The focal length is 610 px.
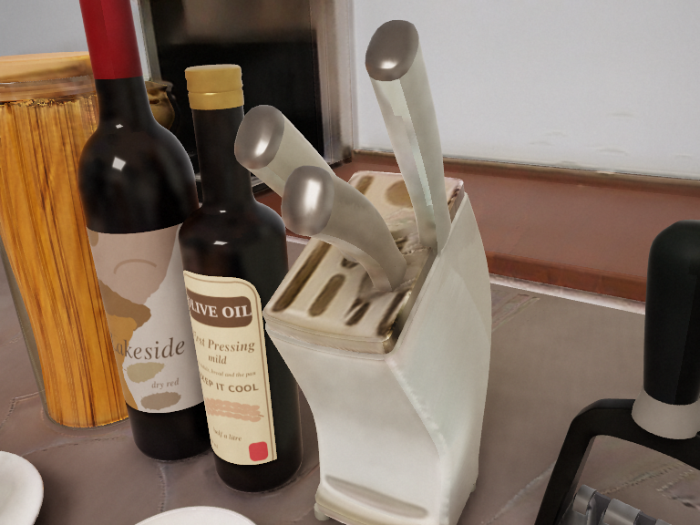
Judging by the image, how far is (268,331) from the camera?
0.289 m

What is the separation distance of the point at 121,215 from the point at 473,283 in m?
0.214

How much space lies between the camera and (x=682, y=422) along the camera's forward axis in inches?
10.96

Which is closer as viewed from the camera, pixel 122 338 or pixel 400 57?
pixel 400 57

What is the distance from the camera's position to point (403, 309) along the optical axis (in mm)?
269

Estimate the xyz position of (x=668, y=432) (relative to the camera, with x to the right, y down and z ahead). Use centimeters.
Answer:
(14.6, 7.8, 28.0)

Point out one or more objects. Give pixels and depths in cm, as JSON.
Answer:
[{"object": "grey handled kitchen knife", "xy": [427, 183], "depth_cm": 25.1}]

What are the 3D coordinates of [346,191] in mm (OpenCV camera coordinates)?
(-1, -23, 199)

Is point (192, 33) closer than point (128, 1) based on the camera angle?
No

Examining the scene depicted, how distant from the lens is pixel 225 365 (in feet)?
1.218

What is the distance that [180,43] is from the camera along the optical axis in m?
1.900

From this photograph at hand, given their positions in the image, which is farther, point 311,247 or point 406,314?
point 311,247

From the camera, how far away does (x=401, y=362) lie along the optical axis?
0.270m

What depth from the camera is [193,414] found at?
0.435m

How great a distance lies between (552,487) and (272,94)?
62.82 inches

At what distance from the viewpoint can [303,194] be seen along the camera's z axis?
0.187 meters

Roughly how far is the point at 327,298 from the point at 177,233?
0.150m
